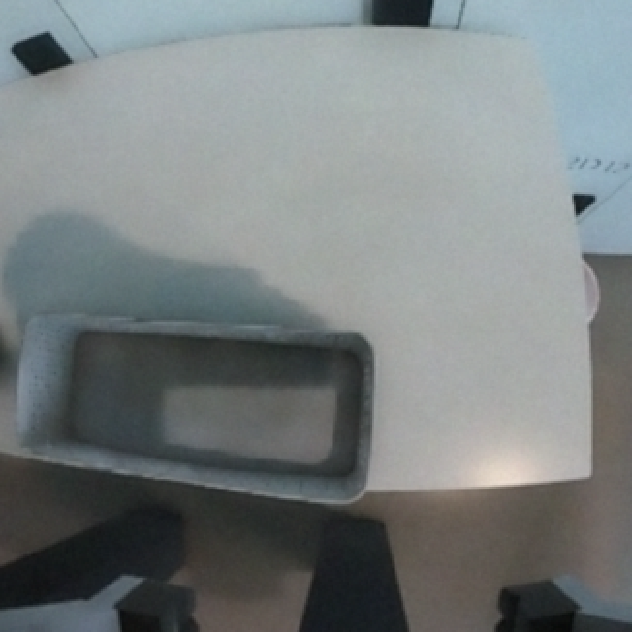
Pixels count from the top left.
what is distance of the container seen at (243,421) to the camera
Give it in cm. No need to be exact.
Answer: about 31 centimeters
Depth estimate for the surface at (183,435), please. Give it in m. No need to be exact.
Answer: about 0.31 meters
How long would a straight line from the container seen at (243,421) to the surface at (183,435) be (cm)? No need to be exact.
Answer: about 5 centimeters
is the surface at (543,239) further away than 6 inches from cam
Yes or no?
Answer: yes
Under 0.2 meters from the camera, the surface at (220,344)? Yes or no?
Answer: no
